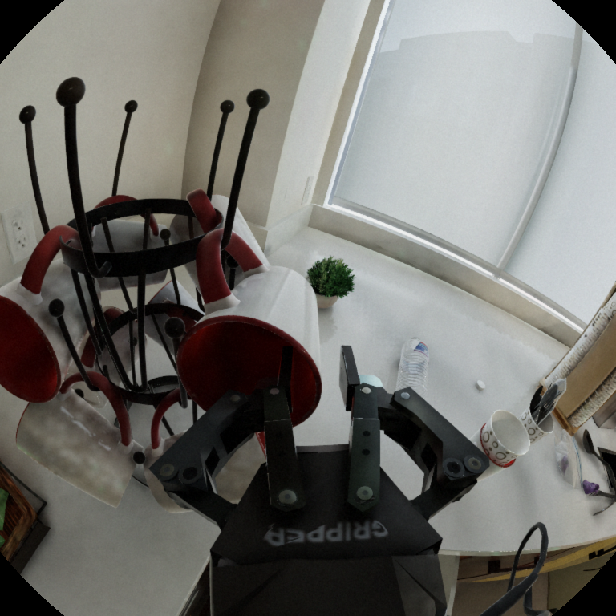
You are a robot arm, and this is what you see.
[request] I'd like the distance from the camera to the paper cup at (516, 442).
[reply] That's 31.5 centimeters.
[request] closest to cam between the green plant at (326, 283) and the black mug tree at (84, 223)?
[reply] The closer one is the black mug tree.
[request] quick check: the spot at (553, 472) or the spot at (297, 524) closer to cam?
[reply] Should be the spot at (297, 524).
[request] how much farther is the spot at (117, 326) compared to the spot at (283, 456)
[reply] 15.7 centimeters farther.
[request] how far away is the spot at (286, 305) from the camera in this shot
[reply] Maybe 15.9 centimeters.
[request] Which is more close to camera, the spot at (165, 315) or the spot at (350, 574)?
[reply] The spot at (350, 574) is nearer the lens.
